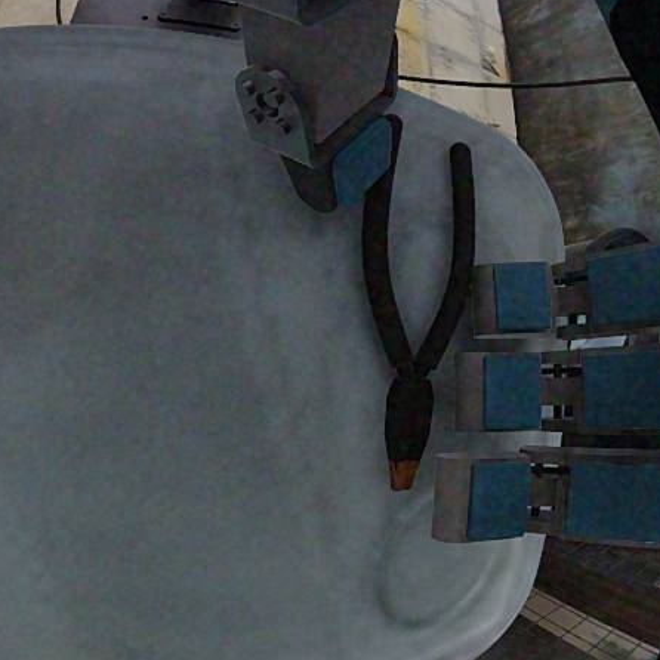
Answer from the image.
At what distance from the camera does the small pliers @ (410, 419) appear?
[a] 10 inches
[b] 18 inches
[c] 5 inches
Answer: c
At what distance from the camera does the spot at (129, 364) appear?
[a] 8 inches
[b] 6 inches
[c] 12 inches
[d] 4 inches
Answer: d
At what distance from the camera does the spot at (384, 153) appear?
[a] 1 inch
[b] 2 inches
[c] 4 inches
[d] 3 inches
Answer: c
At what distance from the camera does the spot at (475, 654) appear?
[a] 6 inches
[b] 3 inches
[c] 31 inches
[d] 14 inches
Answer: a
